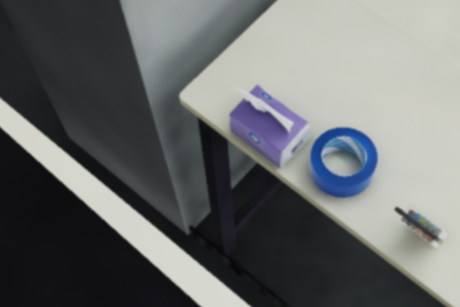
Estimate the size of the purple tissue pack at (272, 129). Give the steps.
Physical size ≈ 13.8 cm
Edge pixels: (238, 103), (299, 149)
Size in the image = √((299 - 238)² + (149 - 103)²) = 76 px
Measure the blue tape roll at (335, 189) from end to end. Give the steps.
Physical size ≈ 12.6 cm
Edge pixels: (343, 127), (343, 197)
Size in the image = 197 - 127 = 70 px
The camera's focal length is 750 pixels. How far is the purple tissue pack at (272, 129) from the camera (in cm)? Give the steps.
Depth = focal length × physical size / size in the image = 750 × 13.8 / 76 = 136.2 cm
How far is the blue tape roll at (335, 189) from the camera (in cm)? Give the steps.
Depth = focal length × physical size / size in the image = 750 × 12.6 / 70 = 135.0 cm
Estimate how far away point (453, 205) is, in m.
1.337
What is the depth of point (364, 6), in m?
1.510
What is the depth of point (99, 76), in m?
1.632
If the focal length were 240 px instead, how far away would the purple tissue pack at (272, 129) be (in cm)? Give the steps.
Depth = focal length × physical size / size in the image = 240 × 13.8 / 76 = 43.6 cm
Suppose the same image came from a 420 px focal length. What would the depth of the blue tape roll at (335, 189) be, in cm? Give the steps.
Depth = focal length × physical size / size in the image = 420 × 12.6 / 70 = 75.6 cm
